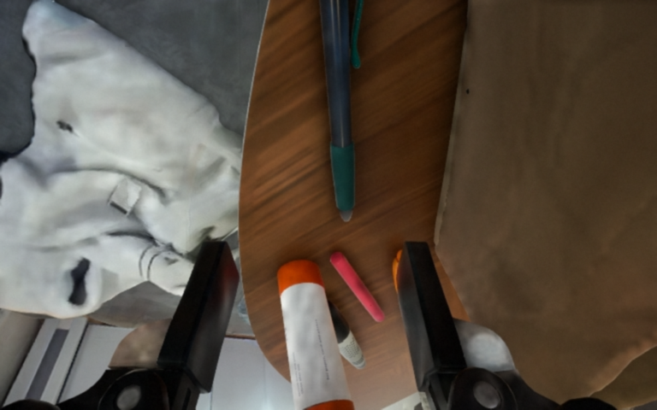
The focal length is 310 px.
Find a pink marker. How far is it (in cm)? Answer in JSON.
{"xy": [364, 295], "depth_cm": 21.8}
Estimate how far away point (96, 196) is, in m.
0.611
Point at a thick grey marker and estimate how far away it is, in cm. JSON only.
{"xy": [352, 347], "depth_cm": 25.9}
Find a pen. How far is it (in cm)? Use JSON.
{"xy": [340, 84], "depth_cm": 11.2}
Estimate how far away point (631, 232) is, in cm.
6.2
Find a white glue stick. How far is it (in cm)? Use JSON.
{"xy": [318, 376], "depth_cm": 14.3}
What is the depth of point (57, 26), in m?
0.447
